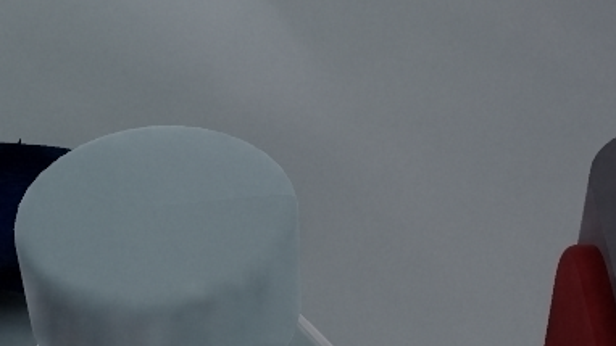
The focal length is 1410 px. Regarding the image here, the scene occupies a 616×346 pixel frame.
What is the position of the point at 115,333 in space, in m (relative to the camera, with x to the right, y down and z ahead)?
(-0.020, 0.016, 0.143)

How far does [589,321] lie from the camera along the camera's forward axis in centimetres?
12.4

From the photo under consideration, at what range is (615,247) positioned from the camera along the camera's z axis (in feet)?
0.42

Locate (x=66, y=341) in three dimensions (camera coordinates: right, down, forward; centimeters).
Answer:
(-2.5, 1.8, 14.7)

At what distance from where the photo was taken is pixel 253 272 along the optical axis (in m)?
0.14

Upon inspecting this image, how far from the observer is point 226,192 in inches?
6.03

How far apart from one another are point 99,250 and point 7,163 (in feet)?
1.18

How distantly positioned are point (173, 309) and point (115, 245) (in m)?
0.01

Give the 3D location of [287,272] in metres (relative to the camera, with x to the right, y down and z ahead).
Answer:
(-0.002, 0.011, 0.150)

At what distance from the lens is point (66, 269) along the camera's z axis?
144 millimetres

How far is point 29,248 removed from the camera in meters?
0.15

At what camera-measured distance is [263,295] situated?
0.15 meters

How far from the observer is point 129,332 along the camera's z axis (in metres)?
0.14

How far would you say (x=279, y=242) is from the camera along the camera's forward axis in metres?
0.15

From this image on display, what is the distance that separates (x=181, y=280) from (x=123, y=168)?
2.0 centimetres
